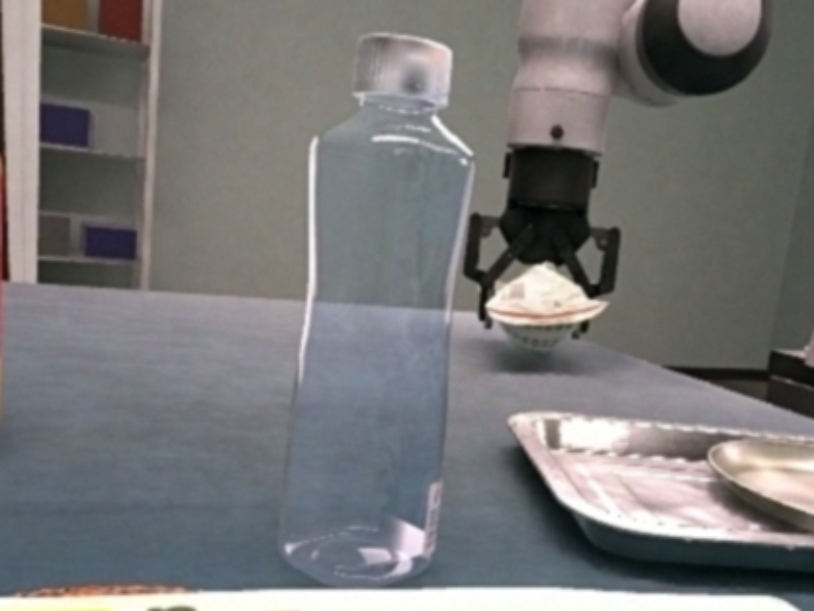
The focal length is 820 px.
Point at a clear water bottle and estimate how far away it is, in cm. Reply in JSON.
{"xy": [355, 525], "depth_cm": 26.3}
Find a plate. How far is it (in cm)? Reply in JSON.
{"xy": [793, 494], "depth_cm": 42.5}
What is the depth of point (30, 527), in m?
0.290
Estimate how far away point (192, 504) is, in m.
0.328
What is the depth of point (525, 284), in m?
0.698
